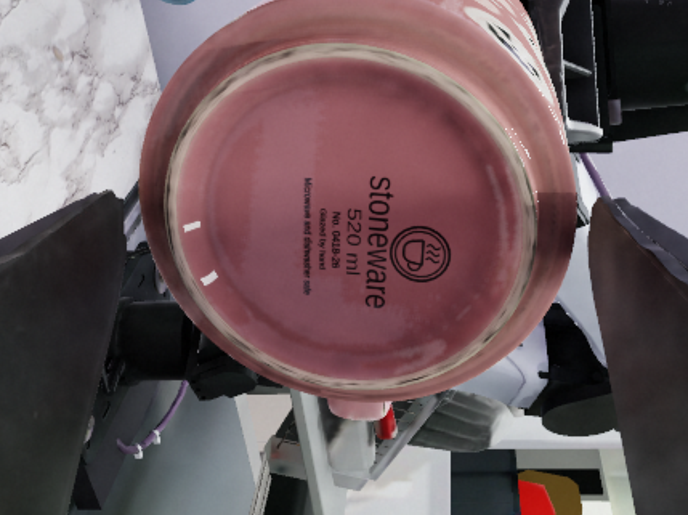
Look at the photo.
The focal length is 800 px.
Is the dark pink mug at pixel <342, 186> less than 2.5 inches away from where the picture was taken?
Nope
Straight-line distance, the spot at <95, 215> to the spot at <48, 504>?
That's roughly 2 inches.
Which one is farther, camera-wise: the spot at <12, 461> or the spot at <629, 175>?
The spot at <629, 175> is farther.
What distance is the spot at <95, 215> from the camera at?
Roughly 6 inches.
Tell me the distance between the camera and the spot at <337, 348>.
I'd say 7 inches.
